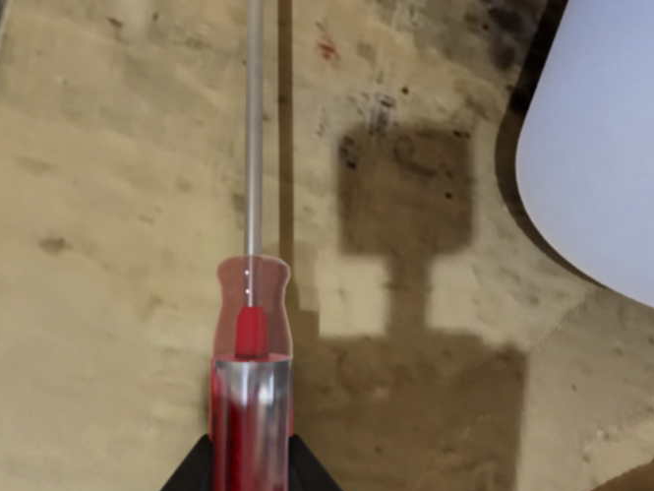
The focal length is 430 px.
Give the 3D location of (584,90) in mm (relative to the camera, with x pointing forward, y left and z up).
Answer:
(114, -58, 36)

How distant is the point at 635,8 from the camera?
10.9 cm

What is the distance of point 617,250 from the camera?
0.417 feet

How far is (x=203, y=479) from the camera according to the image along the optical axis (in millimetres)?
76

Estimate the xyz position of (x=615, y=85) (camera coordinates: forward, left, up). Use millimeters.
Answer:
(107, -60, 34)

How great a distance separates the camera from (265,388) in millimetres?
94

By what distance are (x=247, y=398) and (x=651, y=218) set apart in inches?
3.95

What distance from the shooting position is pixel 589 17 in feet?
0.410

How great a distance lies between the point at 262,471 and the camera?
0.091 metres

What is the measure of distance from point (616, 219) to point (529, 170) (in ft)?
0.090

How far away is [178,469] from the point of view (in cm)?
7.9

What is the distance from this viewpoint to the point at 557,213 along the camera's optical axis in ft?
0.442
